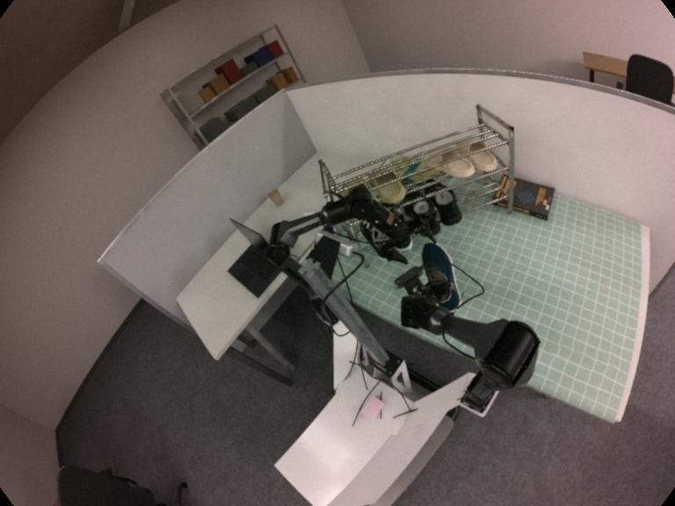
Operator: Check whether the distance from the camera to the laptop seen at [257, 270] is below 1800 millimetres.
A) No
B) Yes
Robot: B) Yes
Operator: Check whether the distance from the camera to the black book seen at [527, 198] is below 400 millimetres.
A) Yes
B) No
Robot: B) No
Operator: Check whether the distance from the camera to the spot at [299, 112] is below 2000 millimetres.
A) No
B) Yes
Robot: B) Yes
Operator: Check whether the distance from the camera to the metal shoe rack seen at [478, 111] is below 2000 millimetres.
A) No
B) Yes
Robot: B) Yes
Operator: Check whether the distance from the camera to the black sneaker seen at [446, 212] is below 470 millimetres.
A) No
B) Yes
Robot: A) No
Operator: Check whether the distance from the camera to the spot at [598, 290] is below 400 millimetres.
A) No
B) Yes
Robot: A) No
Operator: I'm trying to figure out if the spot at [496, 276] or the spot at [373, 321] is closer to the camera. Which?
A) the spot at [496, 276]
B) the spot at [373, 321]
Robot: A) the spot at [496, 276]
